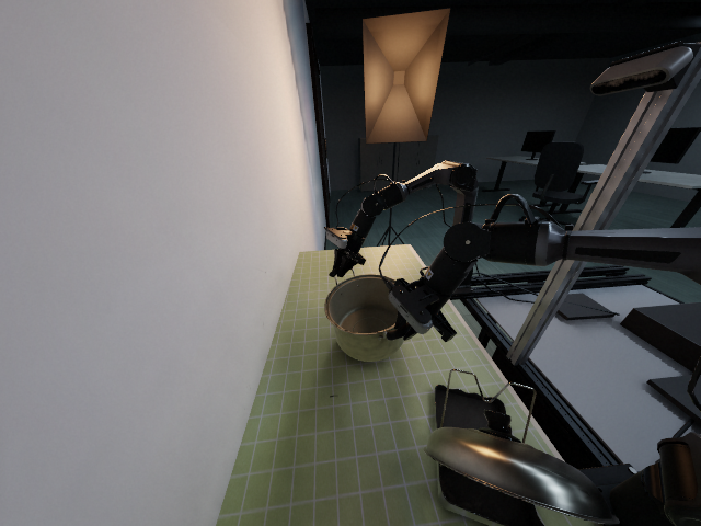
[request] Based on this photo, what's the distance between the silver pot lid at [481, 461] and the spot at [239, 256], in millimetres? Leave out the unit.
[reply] 528
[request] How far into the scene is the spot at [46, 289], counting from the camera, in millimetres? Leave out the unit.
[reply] 166
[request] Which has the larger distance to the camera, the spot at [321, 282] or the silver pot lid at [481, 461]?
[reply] spot at [321, 282]
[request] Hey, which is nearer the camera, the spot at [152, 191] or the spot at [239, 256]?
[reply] spot at [152, 191]
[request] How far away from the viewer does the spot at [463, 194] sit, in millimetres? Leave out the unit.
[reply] 629
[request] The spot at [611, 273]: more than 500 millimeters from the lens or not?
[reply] yes
